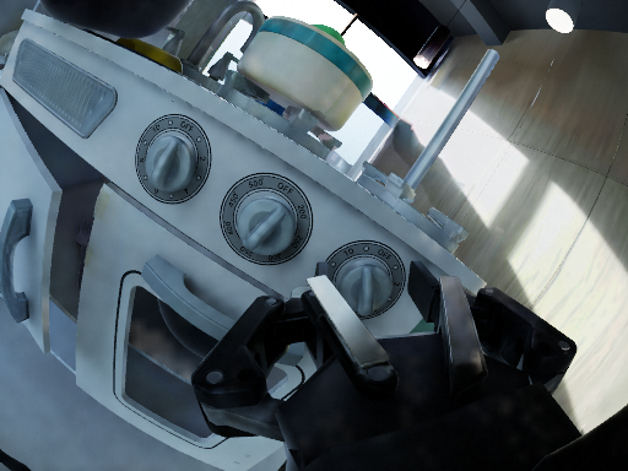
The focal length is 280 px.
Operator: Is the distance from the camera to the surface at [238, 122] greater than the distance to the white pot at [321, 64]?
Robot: no
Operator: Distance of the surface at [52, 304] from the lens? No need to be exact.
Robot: around 28cm
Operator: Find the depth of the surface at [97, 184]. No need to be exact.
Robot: around 43cm
